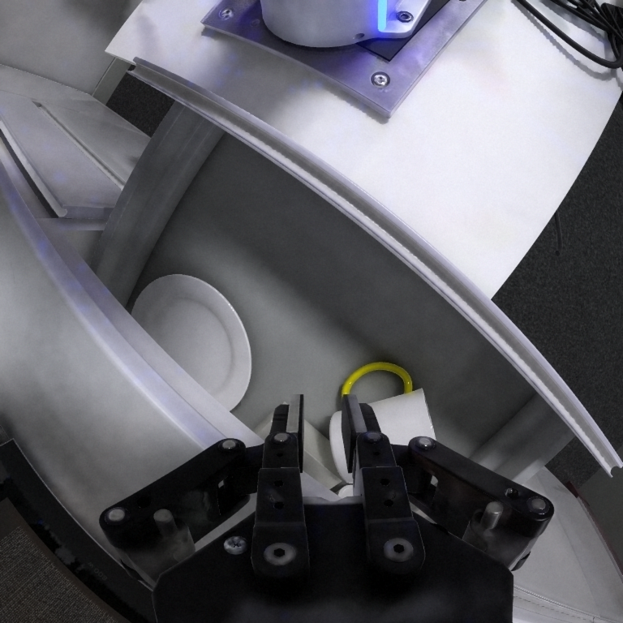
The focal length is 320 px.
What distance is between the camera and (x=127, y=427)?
17.8 cm

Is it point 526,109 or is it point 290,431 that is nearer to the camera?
point 290,431

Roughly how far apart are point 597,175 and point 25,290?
146.9 centimetres

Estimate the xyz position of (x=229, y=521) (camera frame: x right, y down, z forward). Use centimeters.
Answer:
(-5.5, 14.1, 17.4)

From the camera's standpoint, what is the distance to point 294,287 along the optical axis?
337mm

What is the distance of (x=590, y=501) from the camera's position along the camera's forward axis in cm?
93.8

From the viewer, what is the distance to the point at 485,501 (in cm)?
7.2

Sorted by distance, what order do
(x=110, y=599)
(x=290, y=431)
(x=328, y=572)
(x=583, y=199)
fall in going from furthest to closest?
(x=583, y=199), (x=110, y=599), (x=290, y=431), (x=328, y=572)

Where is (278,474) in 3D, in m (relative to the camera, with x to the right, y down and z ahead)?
(-0.009, 0.046, 0.081)

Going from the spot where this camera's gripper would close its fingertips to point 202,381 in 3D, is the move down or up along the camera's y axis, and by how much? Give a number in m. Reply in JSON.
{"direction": "down", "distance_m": 0.040}

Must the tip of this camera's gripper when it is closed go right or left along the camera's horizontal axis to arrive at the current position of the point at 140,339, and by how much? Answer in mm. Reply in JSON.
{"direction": "left", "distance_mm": 149}

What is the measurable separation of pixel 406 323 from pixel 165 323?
0.294 meters

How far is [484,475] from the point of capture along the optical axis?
8.0 cm

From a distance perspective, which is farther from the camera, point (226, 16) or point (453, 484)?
point (226, 16)

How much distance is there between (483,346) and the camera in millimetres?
303

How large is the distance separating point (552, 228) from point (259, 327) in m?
1.038

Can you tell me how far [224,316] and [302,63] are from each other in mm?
279

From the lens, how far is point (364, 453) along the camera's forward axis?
0.323 ft

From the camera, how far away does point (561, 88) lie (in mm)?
188

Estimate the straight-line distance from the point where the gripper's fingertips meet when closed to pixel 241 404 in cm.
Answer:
25.7

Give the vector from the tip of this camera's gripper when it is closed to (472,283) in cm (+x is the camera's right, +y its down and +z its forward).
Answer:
(9.3, -6.8, 2.2)

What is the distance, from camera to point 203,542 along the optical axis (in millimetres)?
189

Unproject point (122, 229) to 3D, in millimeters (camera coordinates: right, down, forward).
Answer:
(-218, -95, 311)

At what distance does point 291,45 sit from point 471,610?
14.69 inches

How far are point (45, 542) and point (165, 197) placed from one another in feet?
1.361

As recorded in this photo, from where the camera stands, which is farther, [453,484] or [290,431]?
[290,431]

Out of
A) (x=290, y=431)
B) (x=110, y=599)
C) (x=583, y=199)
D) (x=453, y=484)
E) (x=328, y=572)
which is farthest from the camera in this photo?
(x=583, y=199)
